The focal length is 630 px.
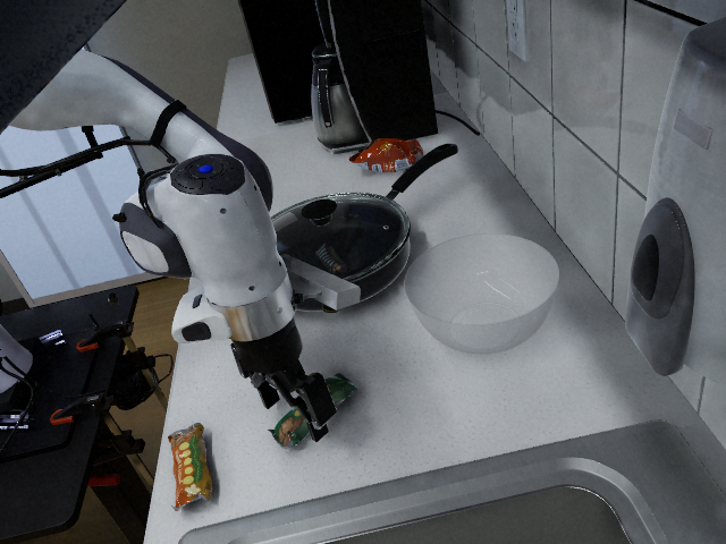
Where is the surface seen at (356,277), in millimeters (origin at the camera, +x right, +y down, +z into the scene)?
(-9, 8, 923)

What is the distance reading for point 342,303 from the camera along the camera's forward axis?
0.683 meters

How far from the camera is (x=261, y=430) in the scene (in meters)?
0.798

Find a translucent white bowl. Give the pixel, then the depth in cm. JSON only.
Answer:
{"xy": [486, 271], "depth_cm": 92.3}

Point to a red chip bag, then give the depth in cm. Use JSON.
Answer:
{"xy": [379, 152], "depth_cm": 128.8}

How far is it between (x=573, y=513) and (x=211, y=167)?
52.3cm

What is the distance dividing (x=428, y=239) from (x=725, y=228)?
69.0 cm

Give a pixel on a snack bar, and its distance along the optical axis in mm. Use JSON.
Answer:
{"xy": [187, 445], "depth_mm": 764}

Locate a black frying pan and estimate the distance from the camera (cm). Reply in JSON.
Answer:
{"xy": [376, 281], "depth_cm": 94.8}

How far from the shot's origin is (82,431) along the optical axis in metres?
1.024

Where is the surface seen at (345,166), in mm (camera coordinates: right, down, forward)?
(-39, -234, 1385)

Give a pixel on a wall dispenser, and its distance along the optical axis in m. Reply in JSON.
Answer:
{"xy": [660, 305], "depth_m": 0.464}

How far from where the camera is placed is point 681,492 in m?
0.617

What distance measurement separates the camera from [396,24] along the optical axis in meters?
1.277

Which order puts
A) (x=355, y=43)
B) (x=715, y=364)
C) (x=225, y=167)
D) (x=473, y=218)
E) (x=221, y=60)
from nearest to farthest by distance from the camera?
1. (x=715, y=364)
2. (x=225, y=167)
3. (x=473, y=218)
4. (x=355, y=43)
5. (x=221, y=60)

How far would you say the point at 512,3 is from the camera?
0.950 metres

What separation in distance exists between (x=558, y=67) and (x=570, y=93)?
4.5 centimetres

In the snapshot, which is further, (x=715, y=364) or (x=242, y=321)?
(x=242, y=321)

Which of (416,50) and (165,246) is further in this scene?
(416,50)

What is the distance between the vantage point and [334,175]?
1.359 m

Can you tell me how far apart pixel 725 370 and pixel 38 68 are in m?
0.493

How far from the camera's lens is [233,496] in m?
0.722
